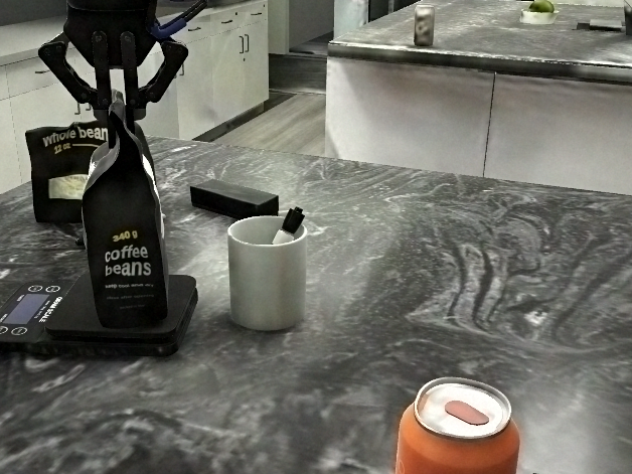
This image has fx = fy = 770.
From this vantage point, how far off is the orange can seen at x=470, y=445?
1: 11 in 2: 15 in
=> 2
Say the depth of the black packet seen at x=137, y=235.
1: 54 in 2: 104 in 3: 28 in
=> 3
depth from camera for the black rectangular block seen at x=227, y=196
1: 83 in 2: 42 in
=> 2
How far is the white mug seen at x=272, y=301 from me, looking through this camera?
1: 31 in 2: 17 in
=> 1
Depth to the surface at x=31, y=326, please.
1: 30 in 2: 15 in
=> 1
Compute the depth of the black scale seen at x=61, y=326 in camera coordinates.
1: 29 in 2: 54 in
=> 1
Depth to the surface at x=104, y=20, please.
1: 27 in 2: 58 in 3: 12 in
=> 1
What's the camera's distance to the surface at x=52, y=46?
1: 5 in 2: 27 in 3: 9 in 4: 15 in
=> 2
